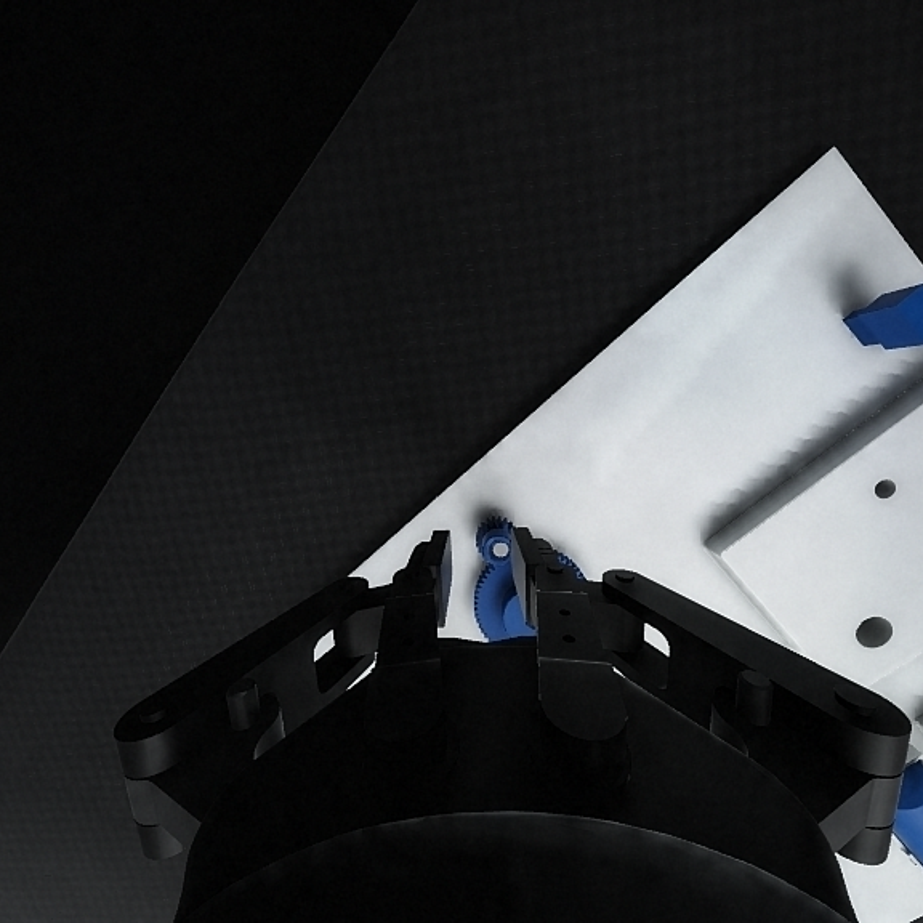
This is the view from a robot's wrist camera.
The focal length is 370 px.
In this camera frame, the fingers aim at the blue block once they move up.
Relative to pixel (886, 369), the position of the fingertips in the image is lower.
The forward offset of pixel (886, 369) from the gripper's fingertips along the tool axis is 45 mm.
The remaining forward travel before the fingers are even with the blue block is 20 mm.
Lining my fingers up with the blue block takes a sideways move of 176 mm right.
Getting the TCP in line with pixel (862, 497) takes 178 mm right and 18 mm up.
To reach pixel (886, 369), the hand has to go right.
